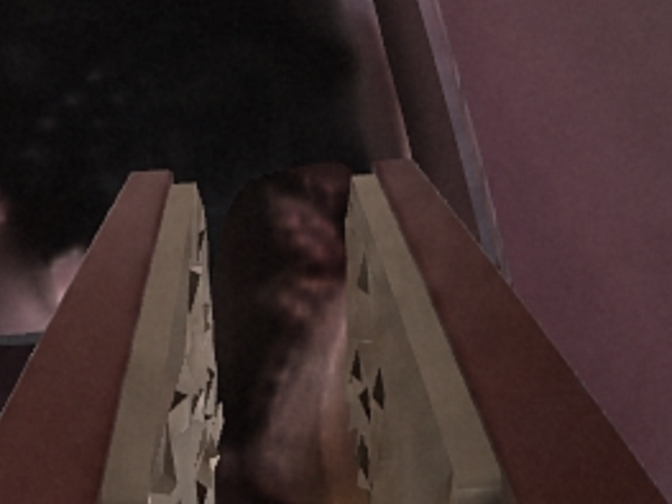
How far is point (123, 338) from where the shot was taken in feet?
0.138

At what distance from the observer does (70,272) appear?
0.127 m

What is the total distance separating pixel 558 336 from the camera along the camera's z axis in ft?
0.373

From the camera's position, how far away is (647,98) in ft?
0.306

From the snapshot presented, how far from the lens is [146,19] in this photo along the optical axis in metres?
0.132

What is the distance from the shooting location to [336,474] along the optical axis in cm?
12.6

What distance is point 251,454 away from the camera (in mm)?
125
